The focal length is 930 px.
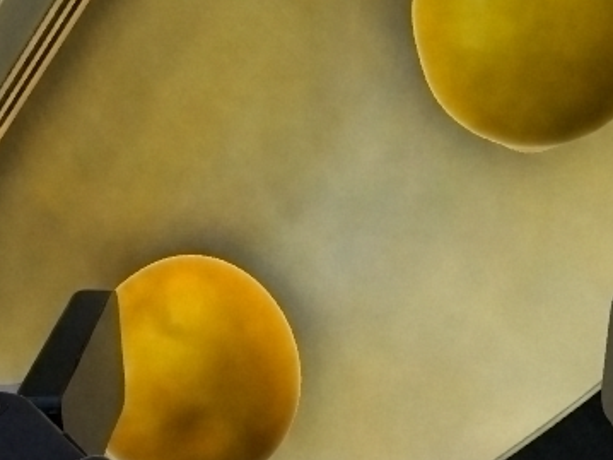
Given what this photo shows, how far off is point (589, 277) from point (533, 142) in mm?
73

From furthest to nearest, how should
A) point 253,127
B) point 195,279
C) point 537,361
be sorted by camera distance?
1. point 537,361
2. point 253,127
3. point 195,279

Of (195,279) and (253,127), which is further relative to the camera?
(253,127)

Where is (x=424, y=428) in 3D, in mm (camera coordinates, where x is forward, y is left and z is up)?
(279, -36, -60)

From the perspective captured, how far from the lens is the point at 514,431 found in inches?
11.03

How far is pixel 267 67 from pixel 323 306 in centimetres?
7.0

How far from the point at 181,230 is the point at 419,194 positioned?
0.07 metres

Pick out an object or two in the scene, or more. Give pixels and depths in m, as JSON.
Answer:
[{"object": "yellow orange fruit", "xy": [178, 390], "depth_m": 0.211}, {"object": "lemon", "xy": [518, 67], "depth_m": 0.189}]

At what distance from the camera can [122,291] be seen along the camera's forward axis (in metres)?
0.23

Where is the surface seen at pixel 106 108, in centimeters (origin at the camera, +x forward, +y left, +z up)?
(24.4, 5.2, 3.2)

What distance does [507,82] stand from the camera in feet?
0.63

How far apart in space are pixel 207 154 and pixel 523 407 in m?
0.12

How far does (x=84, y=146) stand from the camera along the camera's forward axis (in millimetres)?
247

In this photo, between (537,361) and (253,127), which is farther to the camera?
(537,361)

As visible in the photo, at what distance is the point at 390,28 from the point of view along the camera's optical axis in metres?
0.24

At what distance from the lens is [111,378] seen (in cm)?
14.7

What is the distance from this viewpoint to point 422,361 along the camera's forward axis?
0.27 m

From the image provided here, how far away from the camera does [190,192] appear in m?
0.25
